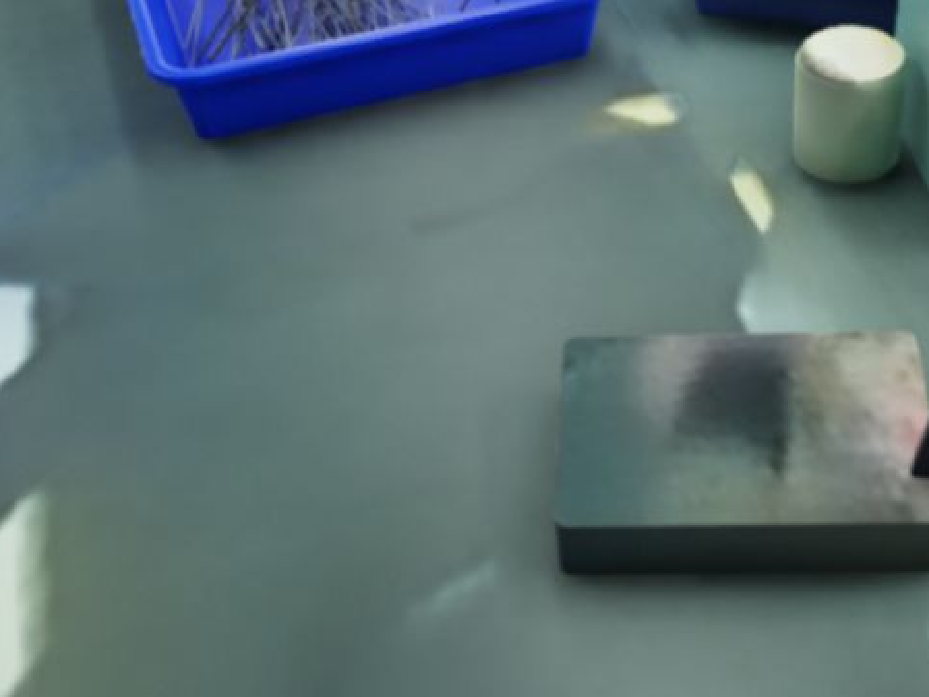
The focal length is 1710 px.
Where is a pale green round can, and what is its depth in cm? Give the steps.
Position in the image: (837, 86)
Endpoints: (846, 183), (853, 25)
Apparent size = sqrt((853 - 846)**2 + (183 - 25)**2) = 158 px
Physical size ~ 8.1 cm
Distance from the camera = focal length * physical size / apparent size = 1710 * 8.1 / 158 = 87.7 cm
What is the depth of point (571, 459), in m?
0.70
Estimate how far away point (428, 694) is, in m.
0.65
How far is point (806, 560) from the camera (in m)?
0.68
